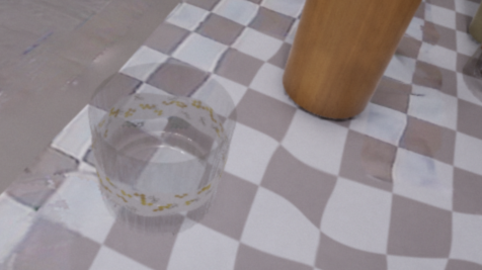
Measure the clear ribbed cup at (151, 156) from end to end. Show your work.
Actual span ≈ 9.5 cm
Edges: (133, 230), (175, 63)
Span in pixels = √((175 - 133)² + (230 - 63)²) = 172 px
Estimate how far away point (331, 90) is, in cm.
30.7
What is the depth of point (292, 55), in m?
0.33
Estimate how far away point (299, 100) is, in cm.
32.8
